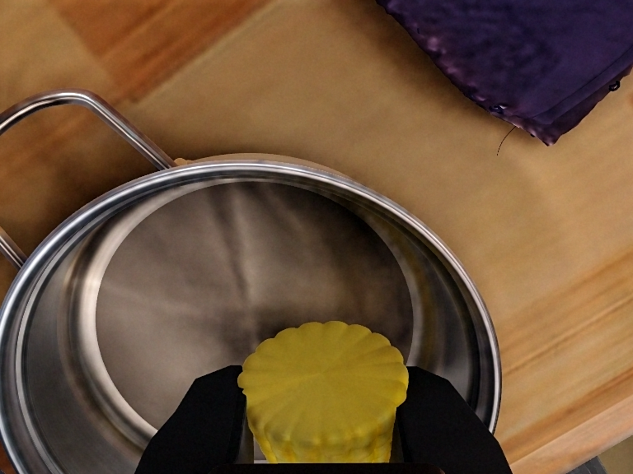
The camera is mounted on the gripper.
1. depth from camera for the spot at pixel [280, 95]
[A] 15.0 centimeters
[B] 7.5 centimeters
A
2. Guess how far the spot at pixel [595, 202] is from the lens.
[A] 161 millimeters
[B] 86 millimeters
A
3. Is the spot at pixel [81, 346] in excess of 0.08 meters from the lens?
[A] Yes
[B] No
A
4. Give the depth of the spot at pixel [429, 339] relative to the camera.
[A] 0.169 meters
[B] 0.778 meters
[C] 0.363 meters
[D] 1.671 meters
A
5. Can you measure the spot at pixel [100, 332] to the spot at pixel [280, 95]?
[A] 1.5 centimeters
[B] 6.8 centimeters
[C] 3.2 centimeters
B
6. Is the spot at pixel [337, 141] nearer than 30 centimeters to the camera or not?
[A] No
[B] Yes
B
